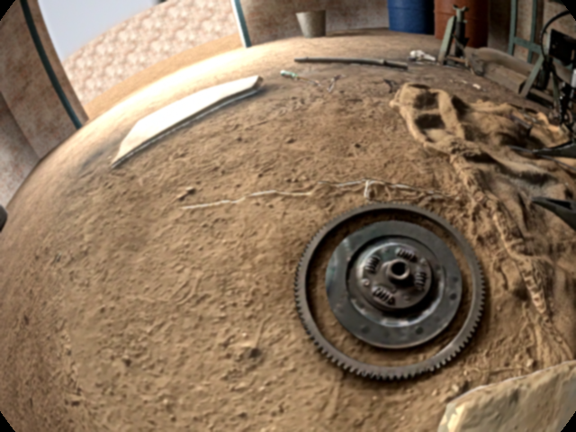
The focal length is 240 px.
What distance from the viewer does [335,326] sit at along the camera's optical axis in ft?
0.848

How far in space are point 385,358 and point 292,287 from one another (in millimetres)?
147

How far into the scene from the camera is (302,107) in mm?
654

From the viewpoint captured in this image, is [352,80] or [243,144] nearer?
[243,144]

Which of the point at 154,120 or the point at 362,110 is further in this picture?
the point at 154,120

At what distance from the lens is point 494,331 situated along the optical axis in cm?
18.6

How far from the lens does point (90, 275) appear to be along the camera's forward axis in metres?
0.376

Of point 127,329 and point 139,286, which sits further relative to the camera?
point 139,286

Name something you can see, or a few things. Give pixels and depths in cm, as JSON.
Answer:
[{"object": "axle stand", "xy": [448, 36], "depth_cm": 72.7}, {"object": "grey clutch disc", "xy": [391, 247], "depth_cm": 29.2}, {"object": "long metal shaft", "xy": [344, 60], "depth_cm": 94.0}, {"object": "dark toothed flywheel ring", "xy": [329, 349], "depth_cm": 22.8}]

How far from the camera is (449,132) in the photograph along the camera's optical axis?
436mm

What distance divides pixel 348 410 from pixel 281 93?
2.842 feet

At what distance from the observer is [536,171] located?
0.983 feet

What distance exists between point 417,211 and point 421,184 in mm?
78

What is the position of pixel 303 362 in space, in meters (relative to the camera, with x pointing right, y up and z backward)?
(0.018, -0.168, -0.239)

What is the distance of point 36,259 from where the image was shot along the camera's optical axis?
45.6 centimetres

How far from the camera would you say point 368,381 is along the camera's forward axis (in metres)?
0.204

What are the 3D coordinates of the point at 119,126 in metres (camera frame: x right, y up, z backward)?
(-0.982, 0.521, -1.087)

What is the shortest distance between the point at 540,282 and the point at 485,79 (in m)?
1.061
